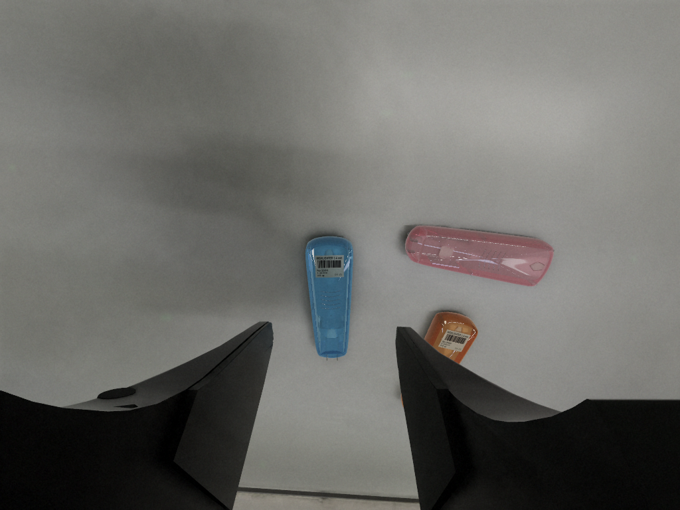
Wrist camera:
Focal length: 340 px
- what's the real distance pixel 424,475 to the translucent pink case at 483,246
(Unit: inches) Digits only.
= 5.1
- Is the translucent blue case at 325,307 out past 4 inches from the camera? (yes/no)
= Yes.
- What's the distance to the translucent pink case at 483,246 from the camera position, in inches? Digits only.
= 7.7
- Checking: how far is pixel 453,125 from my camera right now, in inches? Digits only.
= 7.1
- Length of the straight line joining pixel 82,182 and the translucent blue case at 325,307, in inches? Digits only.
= 6.1
